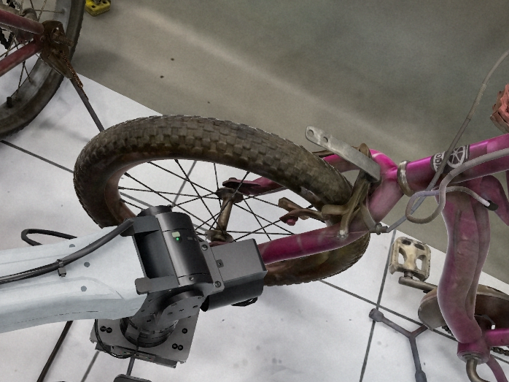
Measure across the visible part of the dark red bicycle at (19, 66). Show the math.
True size ≈ 19.6 cm
Edge pixels: (19, 3), (19, 130)
Apparent size = 130 - 3 = 127 px
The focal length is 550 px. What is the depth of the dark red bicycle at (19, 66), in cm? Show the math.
Depth = focal length * true size / apparent size = 550 * 19.6 / 127 = 84.9 cm
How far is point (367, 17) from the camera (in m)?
1.044
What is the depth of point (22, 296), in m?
0.368
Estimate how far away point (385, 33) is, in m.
1.061
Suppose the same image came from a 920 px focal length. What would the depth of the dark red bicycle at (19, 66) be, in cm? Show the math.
Depth = focal length * true size / apparent size = 920 * 19.6 / 127 = 142.0 cm
